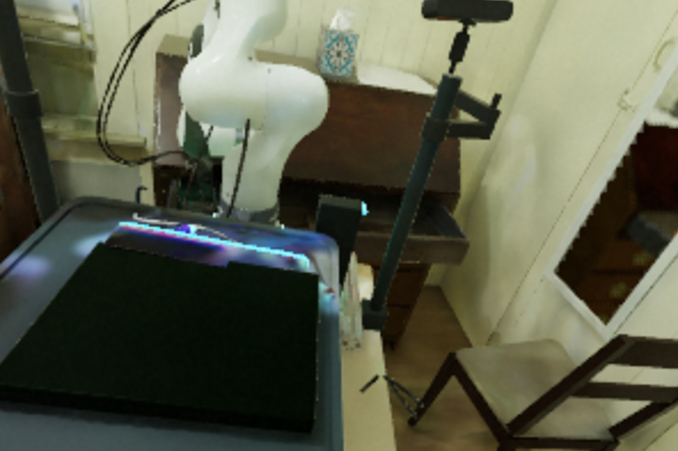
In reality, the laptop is 0.27 meters wide.
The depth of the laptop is 0.41 meters.
